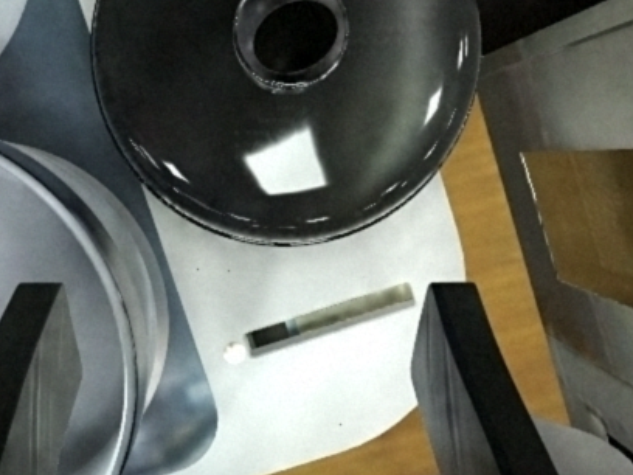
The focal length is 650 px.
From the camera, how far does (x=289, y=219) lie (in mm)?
189

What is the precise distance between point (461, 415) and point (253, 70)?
0.352ft

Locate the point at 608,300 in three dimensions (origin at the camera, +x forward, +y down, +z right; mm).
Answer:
(836, 76, 356)

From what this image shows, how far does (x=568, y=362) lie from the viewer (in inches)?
40.88

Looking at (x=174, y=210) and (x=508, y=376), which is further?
(x=174, y=210)

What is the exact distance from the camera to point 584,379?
100.2 centimetres

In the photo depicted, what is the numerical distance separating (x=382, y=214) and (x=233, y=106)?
56mm

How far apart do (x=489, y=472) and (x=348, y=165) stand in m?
0.119

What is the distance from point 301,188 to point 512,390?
0.110 m

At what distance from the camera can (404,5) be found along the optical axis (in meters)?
0.182

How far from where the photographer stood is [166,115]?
180mm

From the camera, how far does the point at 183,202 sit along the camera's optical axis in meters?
0.188

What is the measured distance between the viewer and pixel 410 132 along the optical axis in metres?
0.187

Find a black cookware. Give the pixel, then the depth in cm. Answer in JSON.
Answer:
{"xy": [309, 25], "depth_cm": 16.4}

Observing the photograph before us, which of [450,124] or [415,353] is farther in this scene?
[450,124]

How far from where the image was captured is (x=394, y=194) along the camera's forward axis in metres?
0.192

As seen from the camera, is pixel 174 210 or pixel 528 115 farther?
pixel 528 115

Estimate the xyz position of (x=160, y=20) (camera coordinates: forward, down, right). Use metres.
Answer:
(0.176, -0.061, -0.044)
